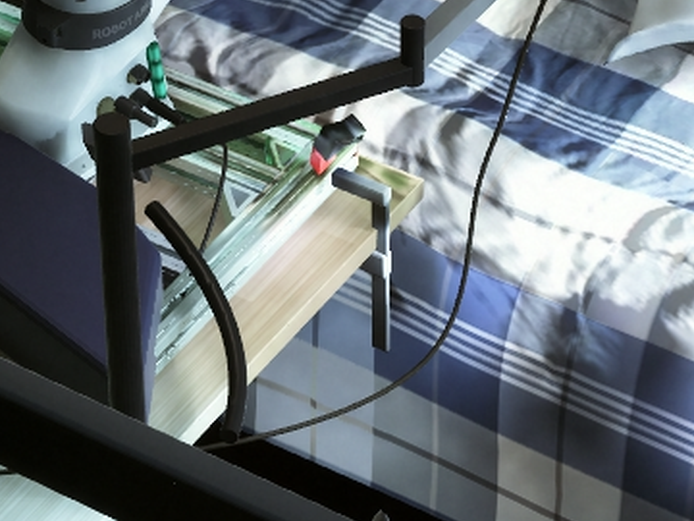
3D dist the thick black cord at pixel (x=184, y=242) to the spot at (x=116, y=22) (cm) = 25
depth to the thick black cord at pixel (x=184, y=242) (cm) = 399
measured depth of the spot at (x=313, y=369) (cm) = 439
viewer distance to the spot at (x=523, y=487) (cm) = 429
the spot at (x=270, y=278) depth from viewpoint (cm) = 408
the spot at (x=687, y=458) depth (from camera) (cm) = 413
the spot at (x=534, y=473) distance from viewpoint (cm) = 427
